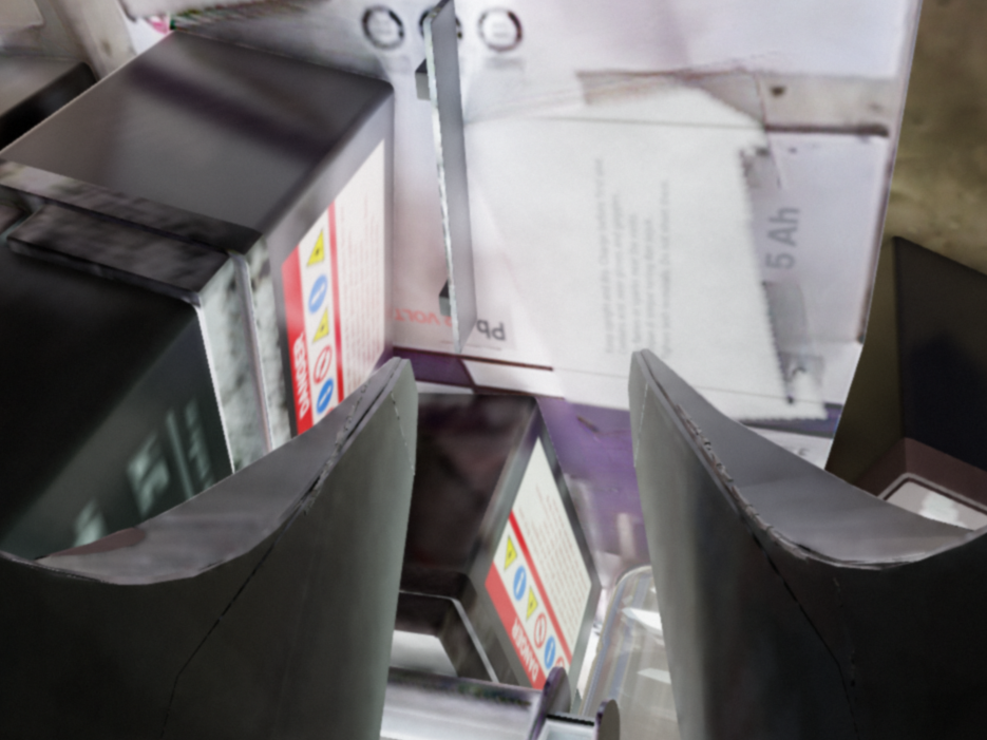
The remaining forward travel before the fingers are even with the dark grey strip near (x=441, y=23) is 9.8 cm.
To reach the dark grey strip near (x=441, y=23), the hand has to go left.
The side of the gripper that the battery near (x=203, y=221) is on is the left.
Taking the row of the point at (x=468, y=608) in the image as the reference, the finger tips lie above it.
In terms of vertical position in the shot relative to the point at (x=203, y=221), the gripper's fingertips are further down.
